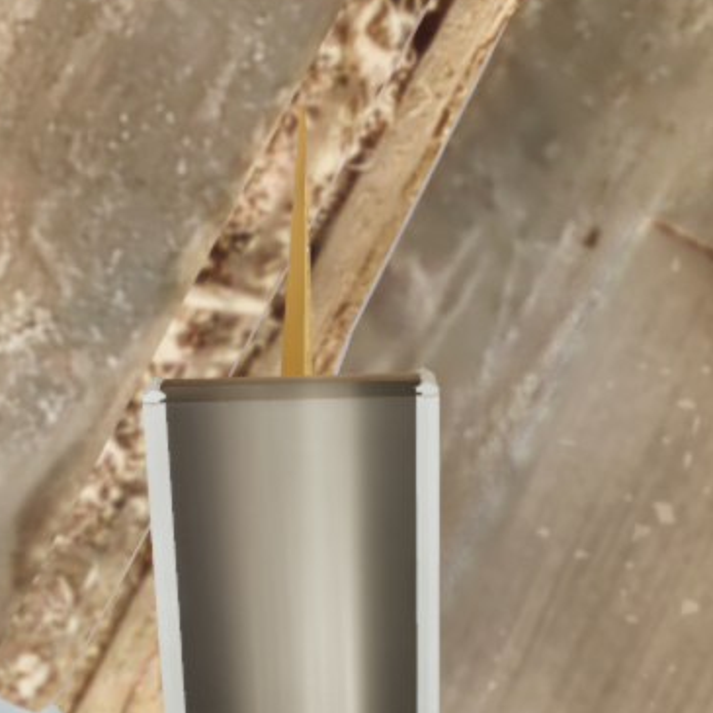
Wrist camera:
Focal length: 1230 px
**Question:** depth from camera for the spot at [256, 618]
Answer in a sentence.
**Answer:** That's 60mm.

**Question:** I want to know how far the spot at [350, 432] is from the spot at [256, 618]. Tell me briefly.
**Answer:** Somewhere around 11mm.

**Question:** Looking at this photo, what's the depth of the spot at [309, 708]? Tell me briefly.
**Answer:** Close to 61mm.

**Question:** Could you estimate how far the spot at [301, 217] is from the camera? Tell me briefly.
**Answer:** Approximately 110mm.

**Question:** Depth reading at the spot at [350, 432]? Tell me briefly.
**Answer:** Looks like 58mm.

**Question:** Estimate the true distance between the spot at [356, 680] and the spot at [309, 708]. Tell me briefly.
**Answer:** About 3mm apart.

